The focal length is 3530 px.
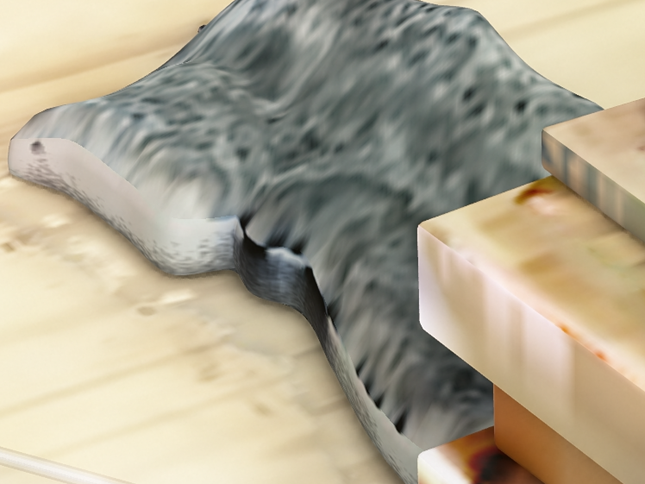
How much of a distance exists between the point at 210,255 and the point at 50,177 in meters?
0.042

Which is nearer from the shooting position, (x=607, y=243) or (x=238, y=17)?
(x=607, y=243)

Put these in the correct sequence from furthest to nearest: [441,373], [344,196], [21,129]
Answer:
[21,129]
[344,196]
[441,373]

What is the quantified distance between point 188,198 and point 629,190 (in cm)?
14.3

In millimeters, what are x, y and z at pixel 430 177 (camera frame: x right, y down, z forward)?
(18, -11, 589)

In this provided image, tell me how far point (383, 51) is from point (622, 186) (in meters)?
0.146

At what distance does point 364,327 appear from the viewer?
565mm

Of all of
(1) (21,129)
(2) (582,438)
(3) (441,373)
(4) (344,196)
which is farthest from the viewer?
(1) (21,129)

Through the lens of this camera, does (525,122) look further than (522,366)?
Yes

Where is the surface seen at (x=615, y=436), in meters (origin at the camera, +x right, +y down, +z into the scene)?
(0.037, 0.025, 0.451)

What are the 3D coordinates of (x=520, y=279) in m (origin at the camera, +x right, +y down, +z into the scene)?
(0.026, 0.005, 0.466)

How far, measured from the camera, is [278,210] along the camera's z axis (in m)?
0.593

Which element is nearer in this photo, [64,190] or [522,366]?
[522,366]

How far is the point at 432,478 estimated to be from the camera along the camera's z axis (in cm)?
49.1

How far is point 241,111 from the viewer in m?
0.616

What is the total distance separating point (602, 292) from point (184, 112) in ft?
0.558

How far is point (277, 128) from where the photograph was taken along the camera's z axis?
610 mm

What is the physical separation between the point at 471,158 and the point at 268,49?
0.056 m

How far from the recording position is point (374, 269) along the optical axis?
1.886ft

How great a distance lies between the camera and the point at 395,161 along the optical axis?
594mm

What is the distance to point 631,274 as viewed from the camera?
0.465m

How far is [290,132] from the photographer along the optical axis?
609 mm

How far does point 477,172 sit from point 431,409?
0.059 m
